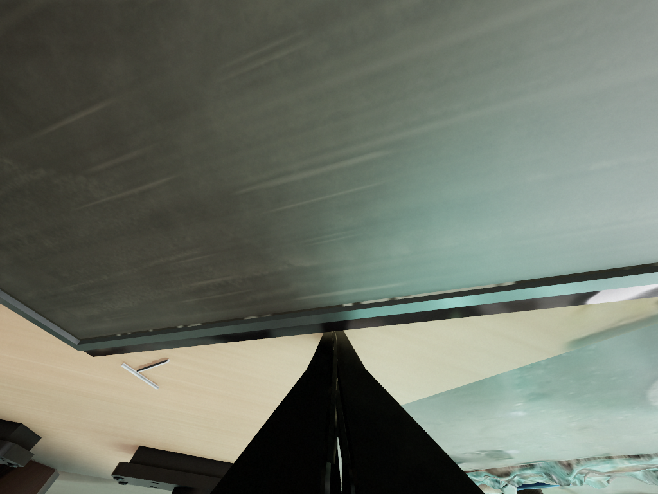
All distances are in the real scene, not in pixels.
The estimated distance from the spot at pixel <383, 272> to the spot at pixel <46, 485> is 0.81 m.
The scene depth at the spot at pixel <387, 277> is 0.06 m.
Of the two, the spot at pixel <322, 308> and the spot at pixel <353, 117>, the farther is the spot at pixel <322, 308>.
When the spot at pixel <46, 485> and the spot at pixel <383, 272> are compared by distance to the camera, the closer is the spot at pixel <383, 272>.
Comparing how far the spot at pixel <586, 210> and the spot at pixel <14, 294> are from the camera, the farther is the spot at pixel <14, 294>.
